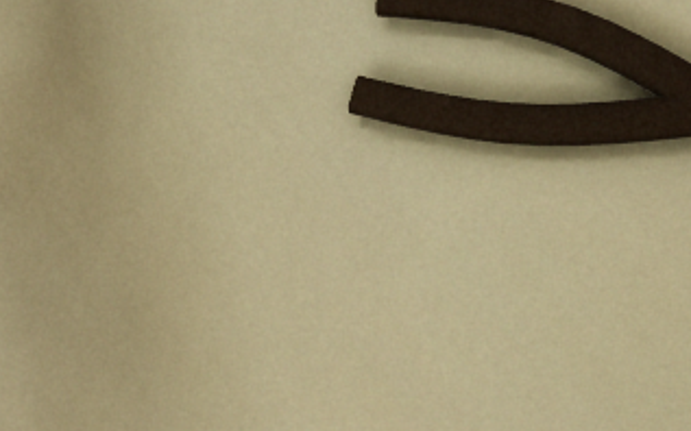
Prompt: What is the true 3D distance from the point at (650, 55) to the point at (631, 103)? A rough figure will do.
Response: roughly 2 centimeters

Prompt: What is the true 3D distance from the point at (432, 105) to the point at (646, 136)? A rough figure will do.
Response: roughly 9 centimeters

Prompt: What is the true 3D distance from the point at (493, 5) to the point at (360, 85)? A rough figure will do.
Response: roughly 7 centimeters

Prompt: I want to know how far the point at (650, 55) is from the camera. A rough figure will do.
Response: Around 38 centimeters.

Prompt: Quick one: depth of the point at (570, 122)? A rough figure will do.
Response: Roughly 38 centimeters.

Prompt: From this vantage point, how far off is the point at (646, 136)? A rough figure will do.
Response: The point at (646, 136) sits about 38 centimeters away.

